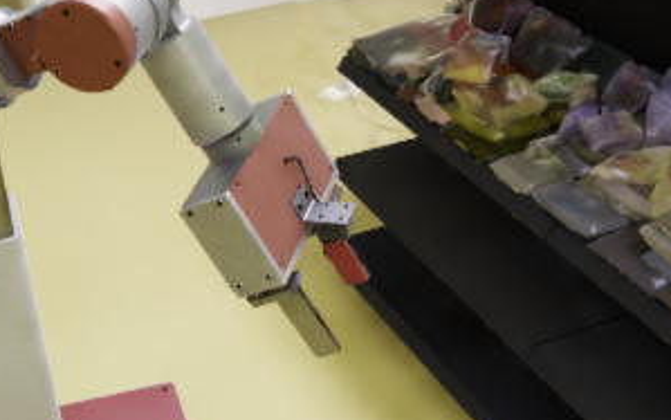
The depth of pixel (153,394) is 2.31 m.
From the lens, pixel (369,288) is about 2.96 m away.
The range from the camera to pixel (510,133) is 2.41 m.
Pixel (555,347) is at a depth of 2.34 m.
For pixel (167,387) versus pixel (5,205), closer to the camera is pixel (5,205).
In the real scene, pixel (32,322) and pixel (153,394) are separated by 0.57 m, point to point.
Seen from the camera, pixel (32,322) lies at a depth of 1.78 m.
